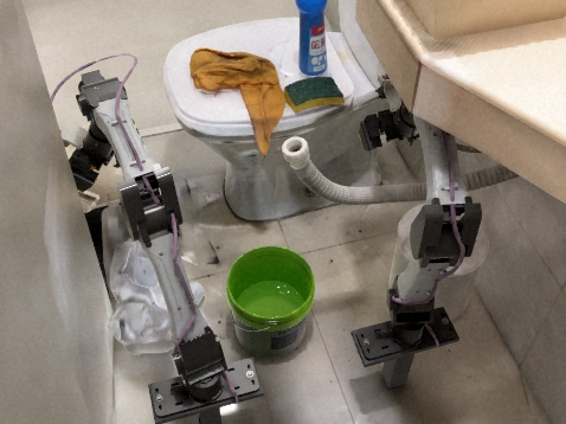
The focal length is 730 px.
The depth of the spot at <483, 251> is one hundred sixty-three centimetres.
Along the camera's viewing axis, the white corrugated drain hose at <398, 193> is one hundred forty-six centimetres out.
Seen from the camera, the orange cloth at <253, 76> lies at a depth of one hundred sixty-three centimetres.
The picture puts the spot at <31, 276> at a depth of one hundred two centimetres.
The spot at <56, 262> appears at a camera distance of one hundred nineteen centimetres.
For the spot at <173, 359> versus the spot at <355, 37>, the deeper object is the spot at <355, 37>.
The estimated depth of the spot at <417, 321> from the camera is one hundred forty-four centimetres.
